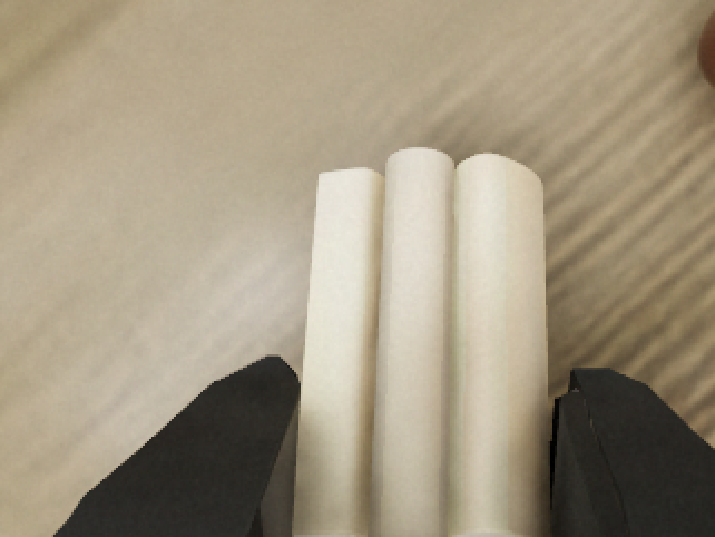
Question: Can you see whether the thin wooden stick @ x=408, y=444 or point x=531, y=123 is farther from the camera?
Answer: point x=531, y=123

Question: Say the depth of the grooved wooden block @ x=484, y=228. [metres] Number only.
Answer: 0.089

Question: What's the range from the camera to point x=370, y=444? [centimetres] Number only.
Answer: 8.7

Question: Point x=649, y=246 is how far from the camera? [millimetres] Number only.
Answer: 127

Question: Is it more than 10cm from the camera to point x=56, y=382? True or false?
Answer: True.

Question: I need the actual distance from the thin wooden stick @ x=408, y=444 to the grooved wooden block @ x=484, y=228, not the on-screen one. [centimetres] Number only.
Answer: 2.7

